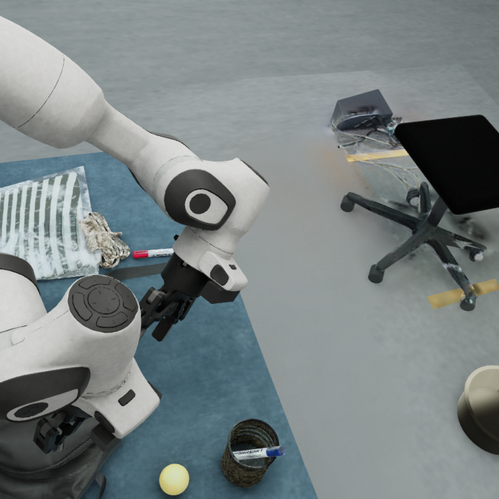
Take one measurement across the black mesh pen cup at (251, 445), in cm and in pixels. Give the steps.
True span ≈ 12.7 cm
Edge pixels: (240, 487), (259, 419)
Span in the image = √((259 - 240)² + (487 - 419)²) = 71 px
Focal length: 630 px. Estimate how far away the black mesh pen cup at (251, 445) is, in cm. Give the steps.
Distance from the camera = focal length · true span / span in the image = 630 · 12.7 / 71 = 112.7 cm
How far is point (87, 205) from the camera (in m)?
1.45
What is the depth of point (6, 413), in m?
0.61
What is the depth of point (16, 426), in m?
1.04
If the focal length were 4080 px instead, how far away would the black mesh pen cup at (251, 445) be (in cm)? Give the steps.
Distance from the camera = focal length · true span / span in the image = 4080 · 12.7 / 71 = 729.8 cm
